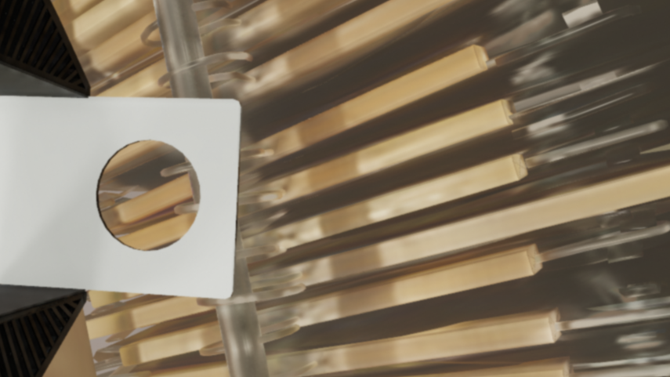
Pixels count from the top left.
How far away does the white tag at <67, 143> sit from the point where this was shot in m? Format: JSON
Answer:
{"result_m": 0.188}
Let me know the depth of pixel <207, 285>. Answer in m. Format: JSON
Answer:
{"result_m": 0.180}
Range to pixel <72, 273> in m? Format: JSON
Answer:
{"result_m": 0.187}
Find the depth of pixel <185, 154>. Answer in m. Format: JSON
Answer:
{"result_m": 0.182}
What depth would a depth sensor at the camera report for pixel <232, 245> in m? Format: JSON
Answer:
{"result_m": 0.179}
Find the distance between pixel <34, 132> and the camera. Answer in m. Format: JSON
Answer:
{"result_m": 0.190}
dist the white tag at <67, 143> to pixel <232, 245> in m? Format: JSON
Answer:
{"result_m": 0.052}
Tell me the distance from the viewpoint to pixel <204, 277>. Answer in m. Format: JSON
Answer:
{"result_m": 0.180}
